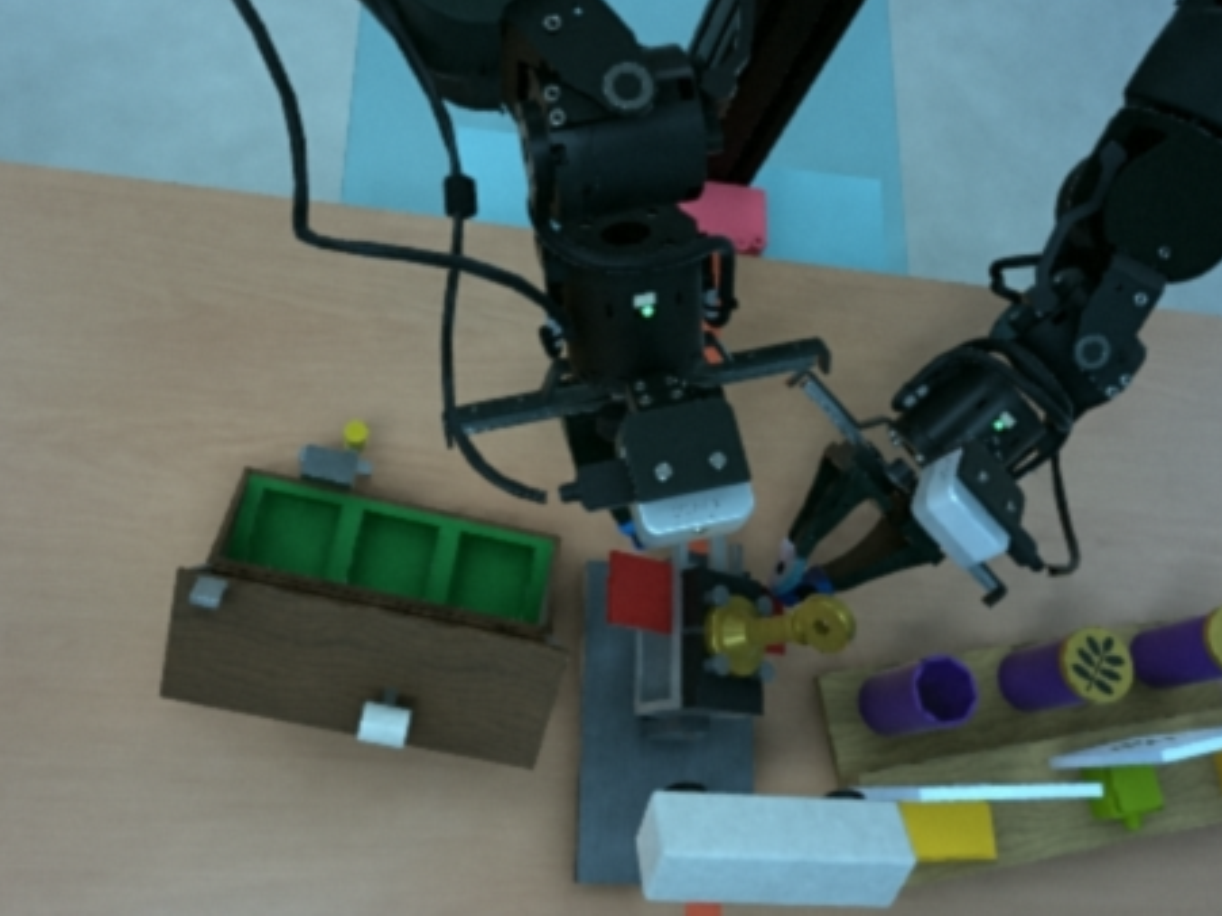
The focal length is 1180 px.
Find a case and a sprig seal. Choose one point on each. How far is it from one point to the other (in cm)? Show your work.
Case: pixel (467, 594), depth: about 64.6 cm
Sprig seal: pixel (1098, 651), depth: about 62.6 cm
Gap across the image: about 33.9 cm
Depth gap = 64.6 - 62.6 = 2.0 cm
Distance = sqrt(gap across the image^2 + depth gap^2) = sqrt(33.9^2 + 2.0^2) = 34.0 cm
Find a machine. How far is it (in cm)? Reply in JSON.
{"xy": [643, 703], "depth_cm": 60.2}
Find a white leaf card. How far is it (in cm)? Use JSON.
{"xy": [965, 817], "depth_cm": 61.2}
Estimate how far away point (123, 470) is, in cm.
64.0
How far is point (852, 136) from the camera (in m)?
1.067
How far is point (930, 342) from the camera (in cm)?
76.7
